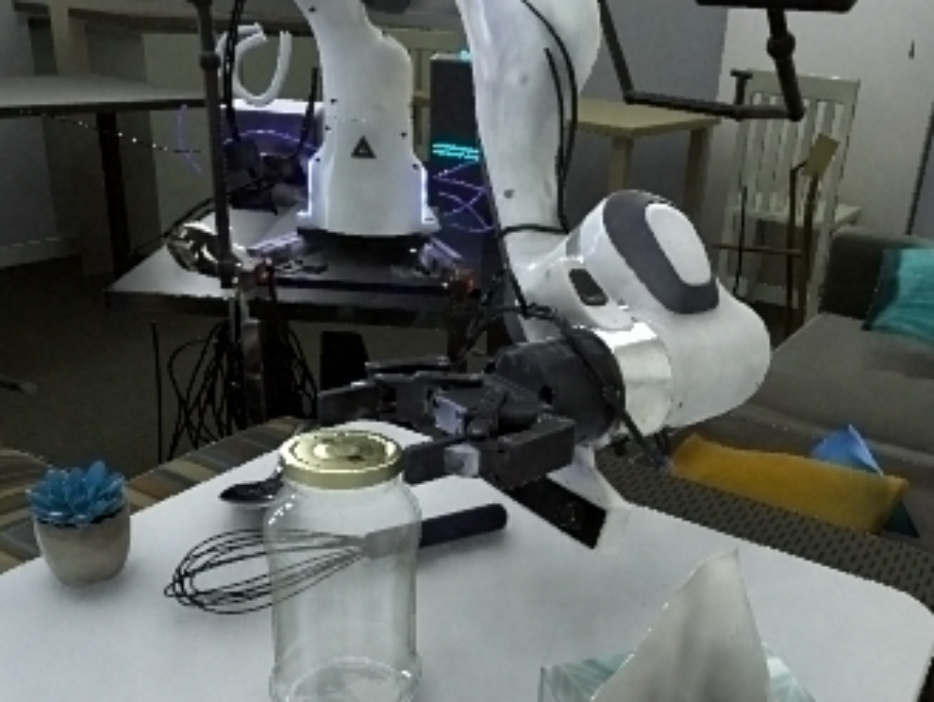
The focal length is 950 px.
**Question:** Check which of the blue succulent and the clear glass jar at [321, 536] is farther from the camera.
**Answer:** the blue succulent

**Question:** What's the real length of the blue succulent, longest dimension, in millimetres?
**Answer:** 84 millimetres

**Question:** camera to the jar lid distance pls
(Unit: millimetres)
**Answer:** 507 millimetres

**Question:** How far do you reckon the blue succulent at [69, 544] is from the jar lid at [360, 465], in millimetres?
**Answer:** 280 millimetres

